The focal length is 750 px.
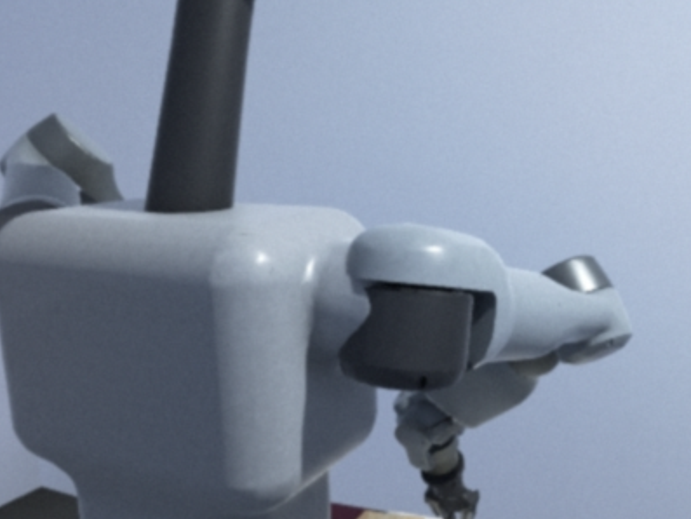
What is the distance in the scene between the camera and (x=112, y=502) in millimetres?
671

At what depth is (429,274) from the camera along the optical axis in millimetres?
532

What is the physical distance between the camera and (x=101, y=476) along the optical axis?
0.65 m

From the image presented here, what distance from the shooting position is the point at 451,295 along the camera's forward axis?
54.2 cm

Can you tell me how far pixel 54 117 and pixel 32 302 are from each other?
0.51 m

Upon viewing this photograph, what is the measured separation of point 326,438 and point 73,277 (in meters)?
0.23

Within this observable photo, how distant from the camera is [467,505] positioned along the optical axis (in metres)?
1.20

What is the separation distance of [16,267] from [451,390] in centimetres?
57.1

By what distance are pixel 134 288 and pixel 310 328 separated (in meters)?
0.13

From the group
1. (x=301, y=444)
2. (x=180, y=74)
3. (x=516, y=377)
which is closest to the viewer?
(x=301, y=444)

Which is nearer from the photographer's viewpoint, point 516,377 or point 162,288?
point 162,288

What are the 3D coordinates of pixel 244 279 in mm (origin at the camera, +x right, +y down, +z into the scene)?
(-69, 15, 534)

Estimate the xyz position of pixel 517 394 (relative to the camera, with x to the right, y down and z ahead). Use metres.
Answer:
(0.220, 0.173, 0.942)

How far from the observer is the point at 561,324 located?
702 millimetres

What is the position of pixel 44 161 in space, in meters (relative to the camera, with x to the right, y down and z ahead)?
(-0.401, -0.130, 1.060)

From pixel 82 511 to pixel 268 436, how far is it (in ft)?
0.83

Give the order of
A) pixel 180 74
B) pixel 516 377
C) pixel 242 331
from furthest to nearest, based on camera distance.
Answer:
pixel 516 377 → pixel 180 74 → pixel 242 331

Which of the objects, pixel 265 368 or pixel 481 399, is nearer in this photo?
pixel 265 368

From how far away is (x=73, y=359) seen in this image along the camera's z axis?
0.62 metres

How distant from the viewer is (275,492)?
56.8cm

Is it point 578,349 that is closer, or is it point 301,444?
point 301,444

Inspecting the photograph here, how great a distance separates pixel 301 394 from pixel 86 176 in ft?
2.09

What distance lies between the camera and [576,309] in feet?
2.39
